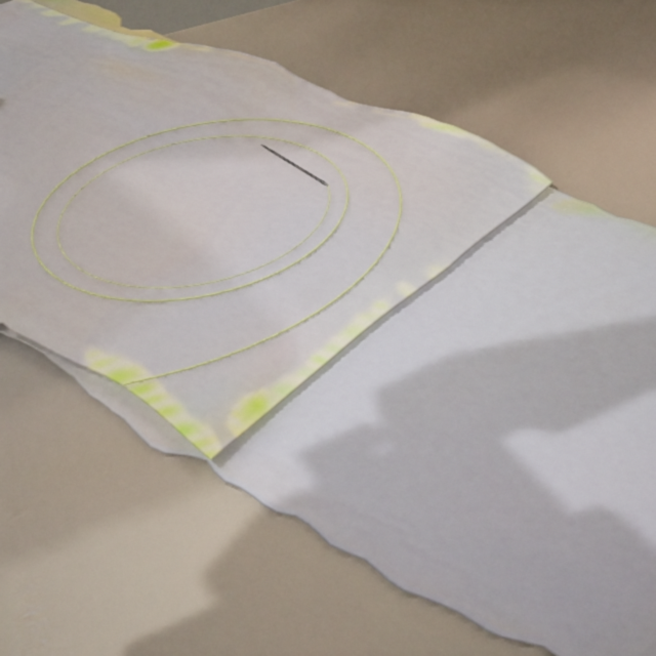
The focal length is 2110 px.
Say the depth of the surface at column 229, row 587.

Depth: 44.2 centimeters.

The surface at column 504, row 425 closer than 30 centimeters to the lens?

no

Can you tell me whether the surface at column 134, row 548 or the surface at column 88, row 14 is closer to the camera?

Should be the surface at column 134, row 548.

